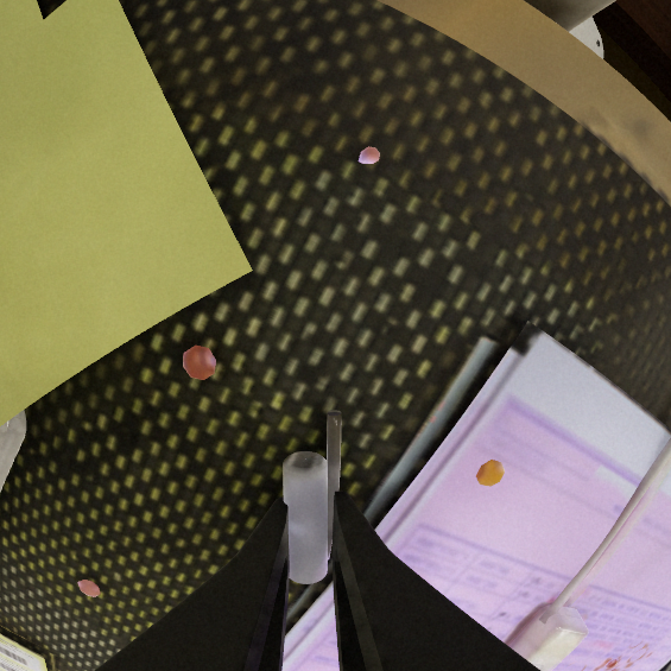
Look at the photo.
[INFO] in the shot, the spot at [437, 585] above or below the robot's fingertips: Below
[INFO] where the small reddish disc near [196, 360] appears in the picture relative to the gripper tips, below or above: Above
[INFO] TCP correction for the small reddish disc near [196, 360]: Left by 2.6 cm and up by 4.1 cm
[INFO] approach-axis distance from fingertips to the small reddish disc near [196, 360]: 0.7 cm
